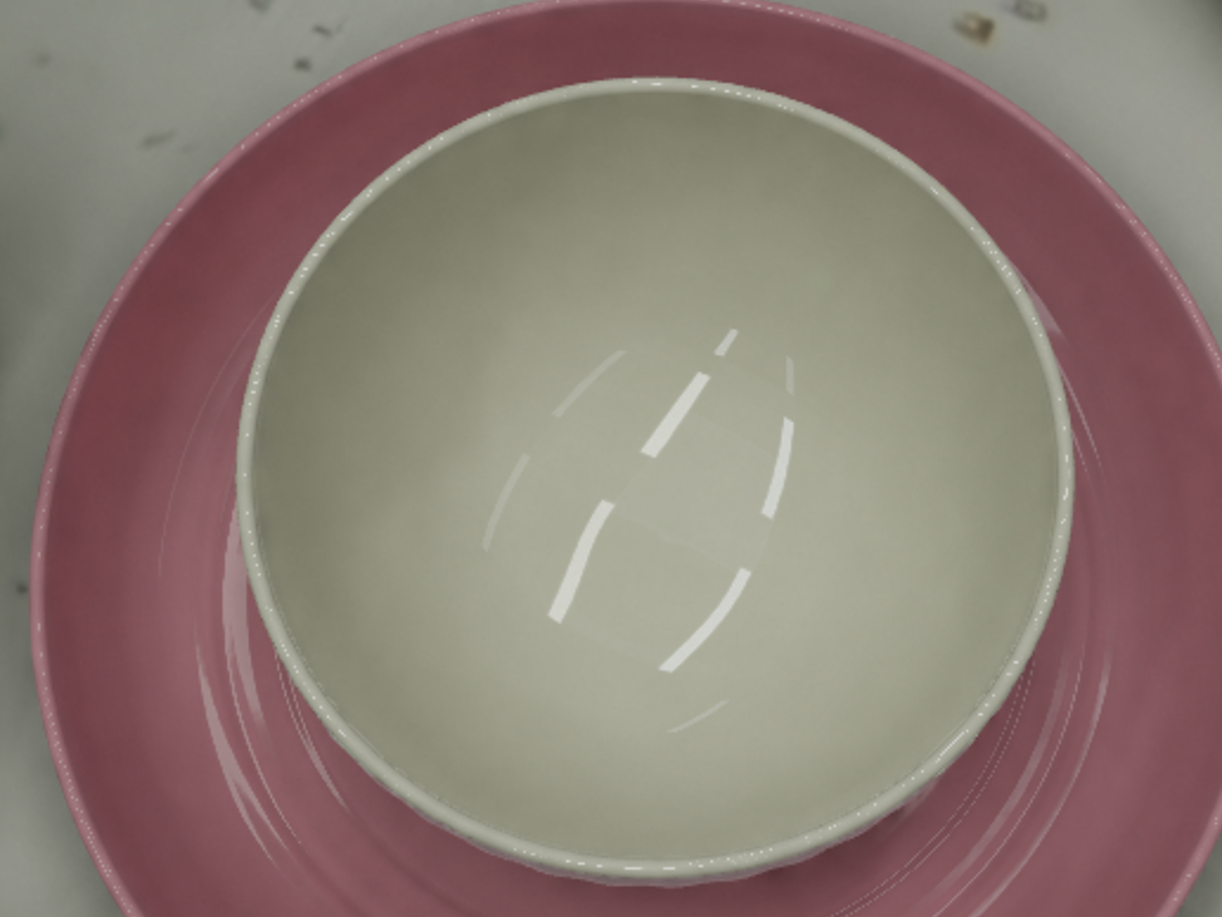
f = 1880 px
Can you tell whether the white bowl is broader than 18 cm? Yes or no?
No
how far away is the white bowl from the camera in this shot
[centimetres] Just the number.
31.8
